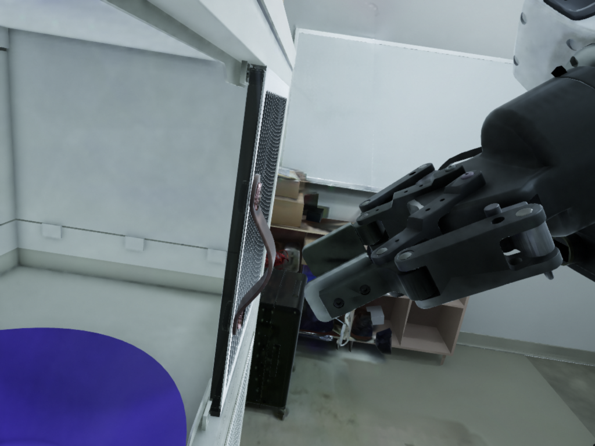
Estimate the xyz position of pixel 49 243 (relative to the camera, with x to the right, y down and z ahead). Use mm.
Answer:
(-288, 23, 447)

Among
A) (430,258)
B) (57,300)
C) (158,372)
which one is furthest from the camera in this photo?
(57,300)

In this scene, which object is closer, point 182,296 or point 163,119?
point 163,119

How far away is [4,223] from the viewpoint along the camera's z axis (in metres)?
0.426

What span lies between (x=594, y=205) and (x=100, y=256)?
46.0 centimetres

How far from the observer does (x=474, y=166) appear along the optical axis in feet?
0.715

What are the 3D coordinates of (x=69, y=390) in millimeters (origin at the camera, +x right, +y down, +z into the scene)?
(-150, 111, 254)

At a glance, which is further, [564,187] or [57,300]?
[57,300]

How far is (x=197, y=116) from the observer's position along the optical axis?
40.2cm

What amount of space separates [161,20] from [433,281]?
0.447 ft

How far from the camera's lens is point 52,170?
0.423 meters

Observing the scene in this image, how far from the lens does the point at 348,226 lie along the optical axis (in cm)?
23.6

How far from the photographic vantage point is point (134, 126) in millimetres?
407

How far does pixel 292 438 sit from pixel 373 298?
194.3 cm

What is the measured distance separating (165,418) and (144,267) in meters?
0.261

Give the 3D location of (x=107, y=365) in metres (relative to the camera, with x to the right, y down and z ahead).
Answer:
(-0.128, 0.096, 0.260)

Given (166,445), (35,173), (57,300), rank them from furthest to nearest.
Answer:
(35,173)
(57,300)
(166,445)

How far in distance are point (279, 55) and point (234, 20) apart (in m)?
0.137

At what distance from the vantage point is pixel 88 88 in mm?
397

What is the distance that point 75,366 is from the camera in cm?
26.1

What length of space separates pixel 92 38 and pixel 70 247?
0.765 feet

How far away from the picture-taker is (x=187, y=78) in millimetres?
391

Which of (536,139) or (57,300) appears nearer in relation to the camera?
(536,139)
